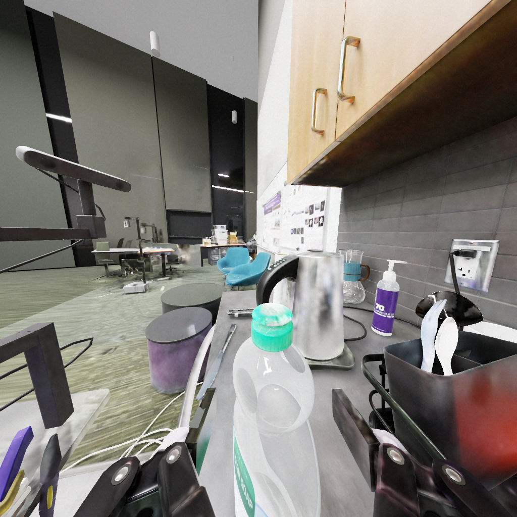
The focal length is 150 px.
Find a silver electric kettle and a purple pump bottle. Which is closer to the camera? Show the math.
Silver electric kettle: pixel (323, 313), depth ≈ 30.9 cm
Purple pump bottle: pixel (381, 317), depth ≈ 42.2 cm
Comparison: 30.9 < 42.2
Answer: silver electric kettle
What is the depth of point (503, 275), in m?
0.313
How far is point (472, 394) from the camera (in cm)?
13.7
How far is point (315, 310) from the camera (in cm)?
31.0
